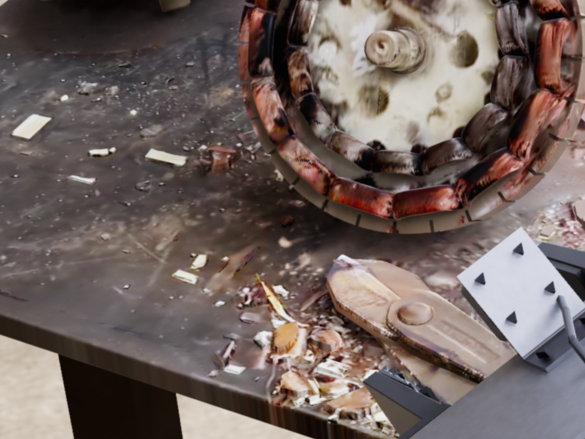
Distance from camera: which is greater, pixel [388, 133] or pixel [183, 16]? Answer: pixel [183, 16]
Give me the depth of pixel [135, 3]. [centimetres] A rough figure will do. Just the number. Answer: 123
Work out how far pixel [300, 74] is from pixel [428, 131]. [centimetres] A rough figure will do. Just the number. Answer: 6
